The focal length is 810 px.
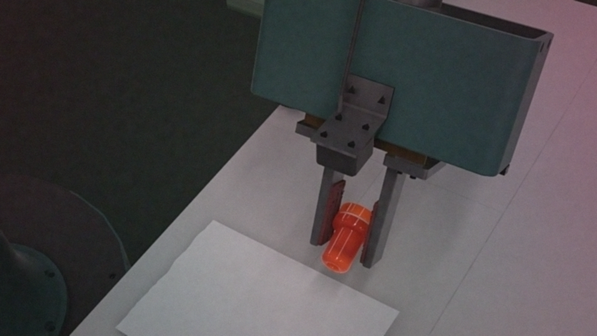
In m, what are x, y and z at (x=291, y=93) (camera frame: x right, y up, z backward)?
(-0.004, 0.042, -0.456)

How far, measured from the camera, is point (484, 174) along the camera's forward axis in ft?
1.358

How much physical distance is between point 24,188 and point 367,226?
0.882m

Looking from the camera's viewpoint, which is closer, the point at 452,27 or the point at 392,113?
the point at 452,27

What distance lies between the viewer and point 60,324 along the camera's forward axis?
1.048 meters

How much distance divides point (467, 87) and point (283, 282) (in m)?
0.192

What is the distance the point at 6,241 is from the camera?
1.000 metres

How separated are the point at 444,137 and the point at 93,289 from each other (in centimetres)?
78.3

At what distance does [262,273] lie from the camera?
0.533m

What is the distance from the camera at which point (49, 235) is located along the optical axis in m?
1.163

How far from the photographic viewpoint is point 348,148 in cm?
41.0

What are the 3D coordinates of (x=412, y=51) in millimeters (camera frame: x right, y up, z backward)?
(59, 60, -415)

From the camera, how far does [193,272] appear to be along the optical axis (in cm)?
53.7

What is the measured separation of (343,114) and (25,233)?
858 millimetres

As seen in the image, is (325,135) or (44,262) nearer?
(325,135)

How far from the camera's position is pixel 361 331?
19.60 inches

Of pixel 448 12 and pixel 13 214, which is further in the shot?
pixel 13 214
